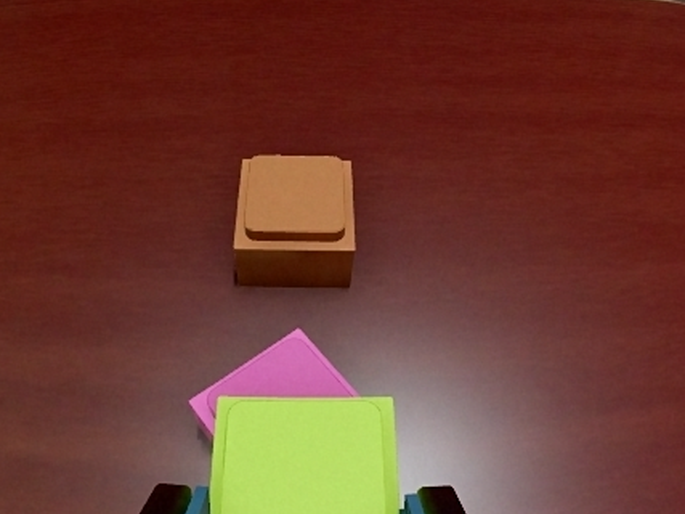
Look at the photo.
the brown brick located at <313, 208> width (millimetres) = 32
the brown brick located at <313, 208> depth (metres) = 0.16
